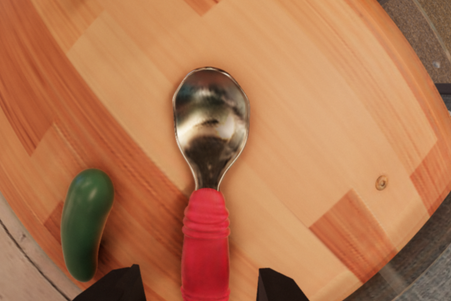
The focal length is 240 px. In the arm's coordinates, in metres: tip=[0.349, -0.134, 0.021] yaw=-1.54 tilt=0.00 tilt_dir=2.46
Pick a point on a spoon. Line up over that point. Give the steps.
Spoon: at (206, 138)
Where the gripper would land: (208, 267)
Error right in the picture ≈ 0.000 m
Error up in the picture ≈ 0.054 m
Picture right, in the arm's axes = (cos(yaw), sin(yaw)) = (cos(-1.54), sin(-1.54)) = (0.031, -1.000)
Picture up, in the arm's axes = (-sin(yaw), cos(yaw)) = (1.000, 0.031)
Move = error right · picture right + error up · picture up = 0.000 · (0.031, -1.000) + 0.054 · (1.000, 0.031) = (0.054, 0.002) m
New position = tip + move = (0.349, -0.134) + (0.054, 0.002) = (0.403, -0.132) m
Distance to move = √(0.054² + 0.002²) = 0.054 m
Lined up to begin with (within 0.02 m)? 0.054 ≥ 0.02, so no
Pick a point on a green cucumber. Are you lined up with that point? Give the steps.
Green cucumber: at (79, 261)
Where the gripper would land: (208, 267)
Error right in the picture ≈ -0.064 m
Error up in the picture ≈ -0.007 m, after correcting for the viewing angle (in raw pixels, the point is above the landing spot)
Picture right, in the arm's axes = (cos(yaw), sin(yaw)) = (cos(-1.54), sin(-1.54)) = (0.031, -1.000)
Picture up, in the arm's axes = (-sin(yaw), cos(yaw)) = (1.000, 0.031)
Move = error right · picture right + error up · picture up = -0.064 · (0.031, -1.000) + (-0.007) · (1.000, 0.031) = (-0.009, 0.064) m
New position = tip + move = (0.349, -0.134) + (-0.009, 0.064) = (0.340, -0.070) m
Distance to move = √((-0.009)² + 0.064²) = 0.065 m
Lined up (within 0.02 m)? 0.065 ≥ 0.02, so no
